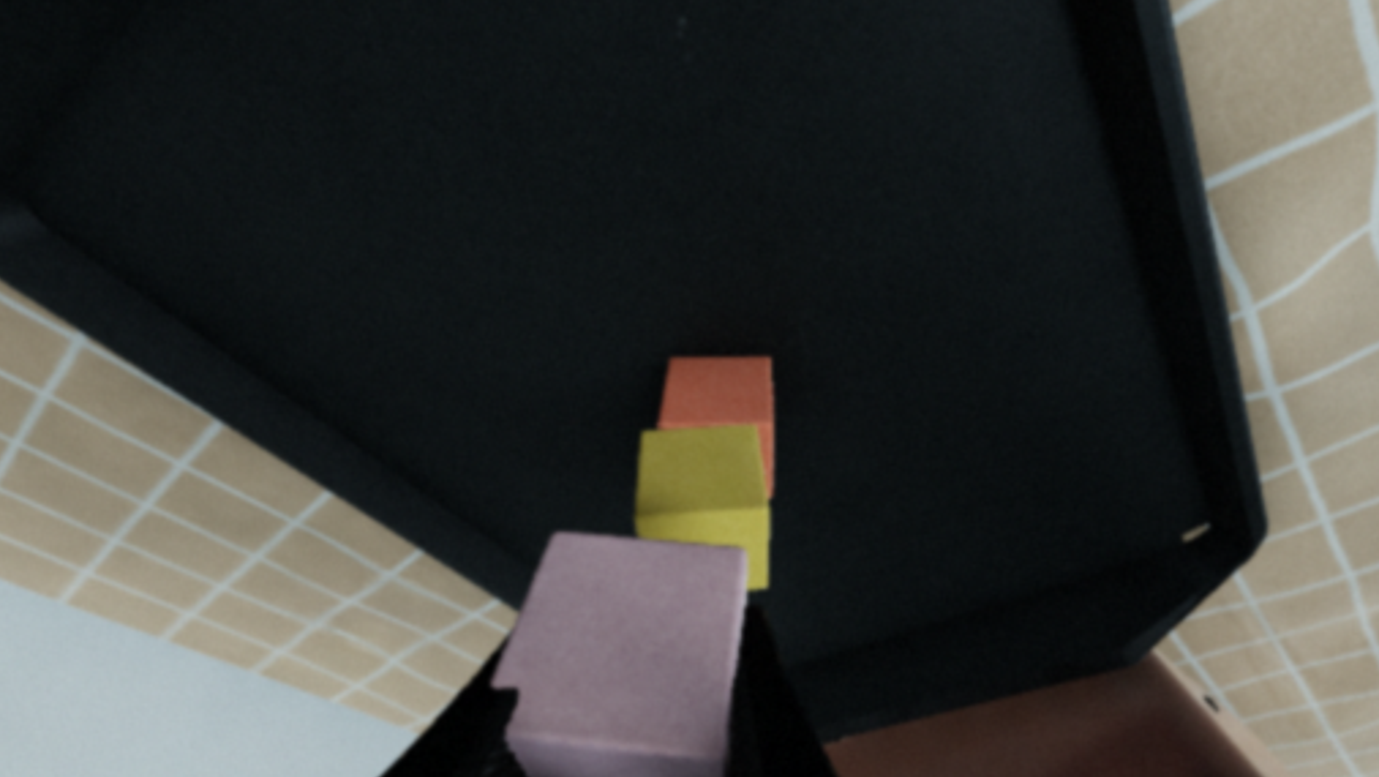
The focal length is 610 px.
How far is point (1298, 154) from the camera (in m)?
0.163
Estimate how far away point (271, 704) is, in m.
0.357
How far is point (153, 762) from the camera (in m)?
0.311
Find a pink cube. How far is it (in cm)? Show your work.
Position in the image: (611, 677)
Opposite edges: (493, 674), (730, 694)
Size in pixels = √((730 − 493)² + (694 − 674)²) = 238 px
True size ≈ 3.4 cm
Distance = focal length × true size / size in pixels = 610 × 3.4 / 238 = 8.7 cm
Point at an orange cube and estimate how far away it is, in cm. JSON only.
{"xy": [688, 383], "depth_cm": 19.8}
